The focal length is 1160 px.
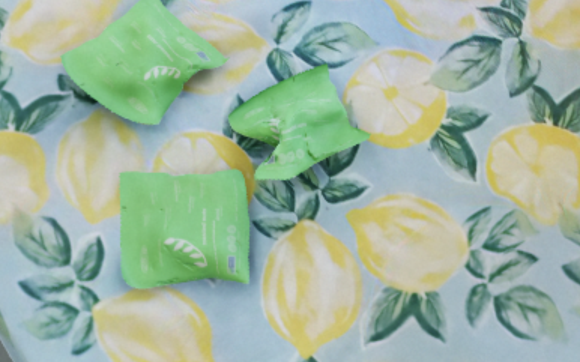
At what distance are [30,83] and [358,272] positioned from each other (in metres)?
0.277

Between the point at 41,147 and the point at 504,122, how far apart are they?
1.103ft

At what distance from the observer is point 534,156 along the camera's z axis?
0.844m

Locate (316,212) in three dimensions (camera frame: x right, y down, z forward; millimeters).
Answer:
(18, 22, 827)

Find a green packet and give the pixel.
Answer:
[175, 224]

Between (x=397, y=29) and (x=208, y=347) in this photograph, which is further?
(x=397, y=29)

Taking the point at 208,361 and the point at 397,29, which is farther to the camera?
the point at 397,29

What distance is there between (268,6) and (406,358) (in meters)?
0.277

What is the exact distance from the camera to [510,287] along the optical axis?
0.814m

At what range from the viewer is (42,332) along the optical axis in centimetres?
79.2

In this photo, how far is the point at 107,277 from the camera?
2.639 feet

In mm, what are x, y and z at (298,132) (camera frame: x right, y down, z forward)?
(6, -33, 807)

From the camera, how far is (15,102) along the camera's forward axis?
83.9 cm

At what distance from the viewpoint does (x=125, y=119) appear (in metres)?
0.841

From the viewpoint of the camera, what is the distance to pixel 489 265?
0.819m

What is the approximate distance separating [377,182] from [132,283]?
18.8 cm

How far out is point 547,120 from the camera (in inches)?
33.52
